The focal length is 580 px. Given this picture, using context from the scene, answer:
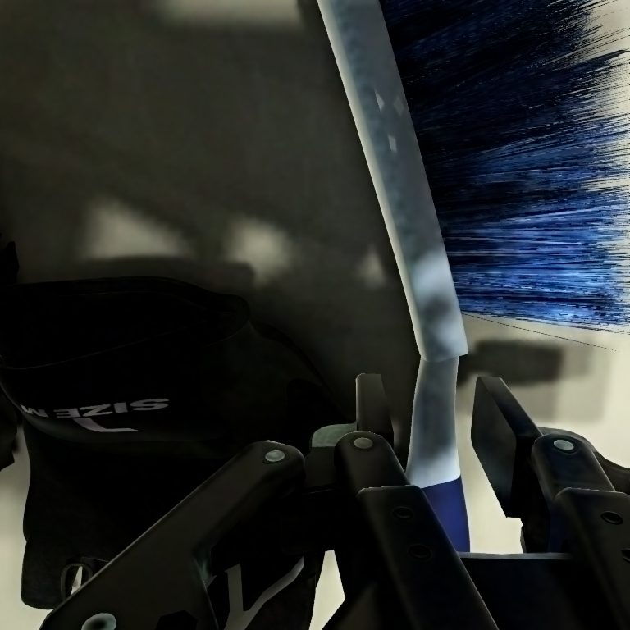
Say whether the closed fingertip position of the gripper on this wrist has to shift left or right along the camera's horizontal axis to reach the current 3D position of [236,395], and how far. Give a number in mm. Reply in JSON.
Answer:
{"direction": "left", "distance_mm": 52}

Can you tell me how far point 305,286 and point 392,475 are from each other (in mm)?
92

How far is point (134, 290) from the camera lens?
15.9cm

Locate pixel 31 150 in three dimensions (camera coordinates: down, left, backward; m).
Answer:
(-0.051, 0.089, -0.182)

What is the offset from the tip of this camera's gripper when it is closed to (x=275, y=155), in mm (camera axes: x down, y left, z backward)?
(-75, 44, -11)

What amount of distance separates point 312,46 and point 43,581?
20.6 centimetres

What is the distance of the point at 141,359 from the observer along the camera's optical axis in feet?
0.462

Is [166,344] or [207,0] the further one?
[207,0]

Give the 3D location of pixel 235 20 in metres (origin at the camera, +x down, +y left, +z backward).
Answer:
(-0.085, 0.023, -0.169)

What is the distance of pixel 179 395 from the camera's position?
0.147m

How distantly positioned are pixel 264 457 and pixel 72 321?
0.096 meters

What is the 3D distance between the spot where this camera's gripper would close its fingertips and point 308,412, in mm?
34

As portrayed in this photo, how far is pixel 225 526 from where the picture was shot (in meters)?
0.096

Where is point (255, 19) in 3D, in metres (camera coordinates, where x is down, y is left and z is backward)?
(-0.086, 0.017, -0.169)

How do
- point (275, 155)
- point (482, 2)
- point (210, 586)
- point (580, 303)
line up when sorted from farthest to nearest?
1. point (275, 155)
2. point (580, 303)
3. point (482, 2)
4. point (210, 586)

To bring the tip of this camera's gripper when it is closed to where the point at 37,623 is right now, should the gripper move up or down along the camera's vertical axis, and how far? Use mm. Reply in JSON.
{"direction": "down", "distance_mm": 100}

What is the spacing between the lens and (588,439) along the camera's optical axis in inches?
8.01

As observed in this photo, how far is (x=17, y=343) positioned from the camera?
174mm

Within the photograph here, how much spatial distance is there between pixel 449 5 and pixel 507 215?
0.053 m

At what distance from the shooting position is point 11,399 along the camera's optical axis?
14.8 centimetres

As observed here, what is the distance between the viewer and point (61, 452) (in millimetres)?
182

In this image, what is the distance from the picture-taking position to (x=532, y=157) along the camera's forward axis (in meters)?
0.141

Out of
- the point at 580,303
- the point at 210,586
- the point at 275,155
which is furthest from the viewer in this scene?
the point at 275,155

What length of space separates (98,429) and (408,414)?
0.337ft

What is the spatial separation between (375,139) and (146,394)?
3.32 inches

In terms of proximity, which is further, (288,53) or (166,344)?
(288,53)

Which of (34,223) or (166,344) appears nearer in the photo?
(166,344)
